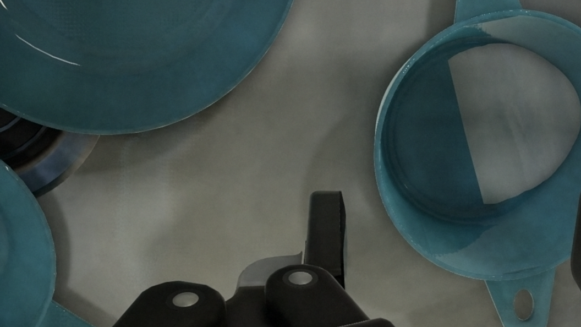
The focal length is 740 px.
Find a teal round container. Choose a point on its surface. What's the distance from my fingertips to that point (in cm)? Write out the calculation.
Where the fingertips would meet: at (456, 222), depth ≈ 17.3 cm
Teal round container: at (495, 248), depth ≈ 30.0 cm
Ahead = object depth − fingertip depth = 30.0 − 17.3 = 12.7 cm
Right of the fingertips ≈ 3.4 cm
Down from the fingertips ≈ 1.0 cm
Straight-line distance = √(ahead² + right² + down²) = √(12.7² + 3.4² + 1.0²) = 13.2 cm
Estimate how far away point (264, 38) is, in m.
0.268
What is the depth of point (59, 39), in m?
0.284
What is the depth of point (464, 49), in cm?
30.5
